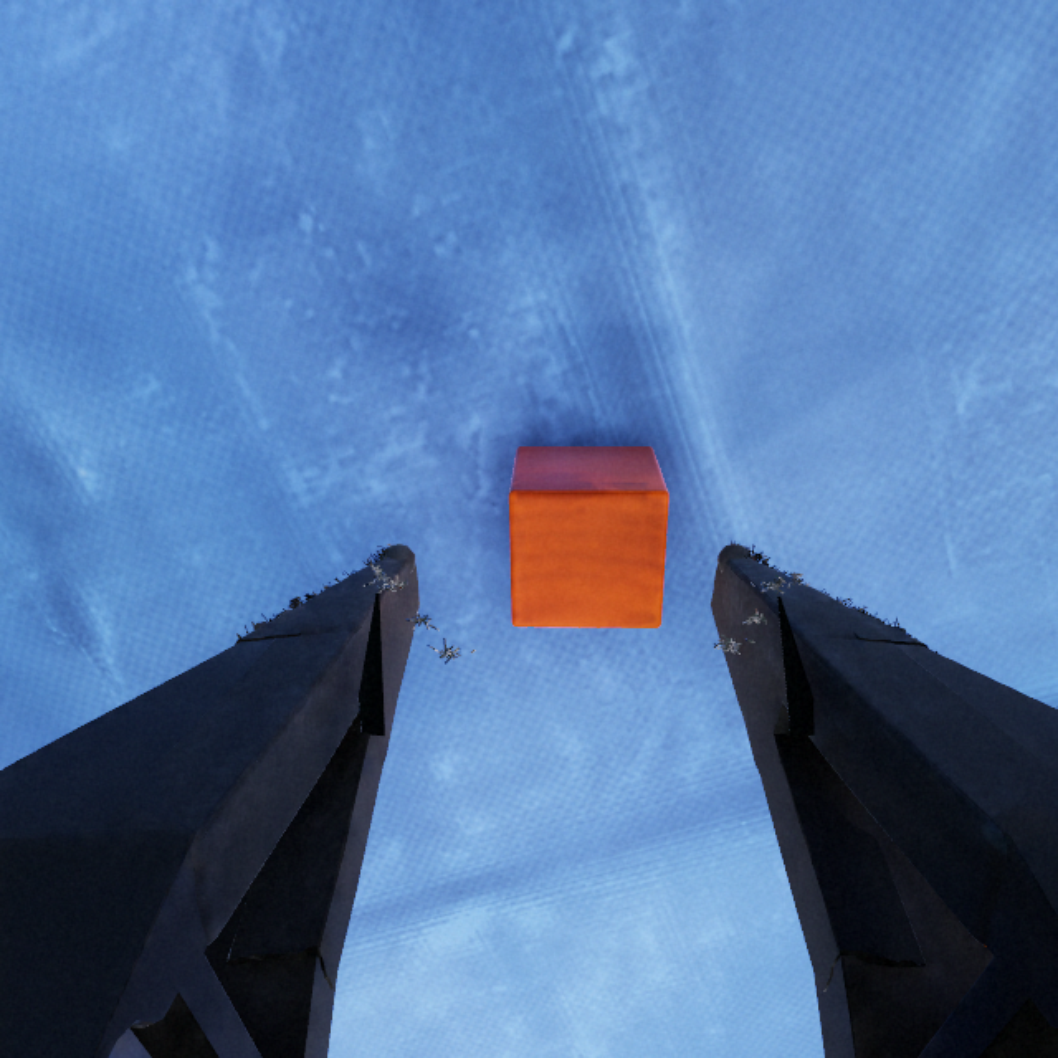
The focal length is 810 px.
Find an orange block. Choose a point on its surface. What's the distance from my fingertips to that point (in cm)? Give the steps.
Where the fingertips would meet: at (564, 588), depth ≈ 13.0 cm
Orange block: at (564, 574), depth ≈ 13.2 cm
Ahead = object depth − fingertip depth = 13.2 − 13.0 = 0.2 cm
Right of the fingertips ≈ 0.0 cm
Down from the fingertips ≈ -0.2 cm
Distance = √(ahead² + right² + down²) = √(0.2² + 0.0² + (-0.2)²) = 0.3 cm
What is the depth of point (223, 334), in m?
0.144
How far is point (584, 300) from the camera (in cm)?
13.9
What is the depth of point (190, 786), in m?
0.067
